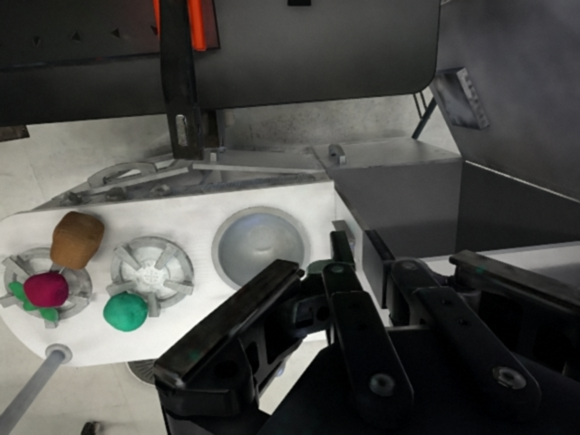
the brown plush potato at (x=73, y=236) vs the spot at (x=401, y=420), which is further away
brown plush potato at (x=73, y=236)

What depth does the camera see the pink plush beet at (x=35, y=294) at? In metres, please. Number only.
0.499

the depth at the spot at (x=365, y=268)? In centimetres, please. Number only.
16.7

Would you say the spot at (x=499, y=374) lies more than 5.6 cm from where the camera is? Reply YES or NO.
YES.

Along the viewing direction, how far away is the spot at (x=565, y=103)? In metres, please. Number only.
0.325

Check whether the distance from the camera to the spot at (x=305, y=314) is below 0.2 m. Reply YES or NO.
YES.

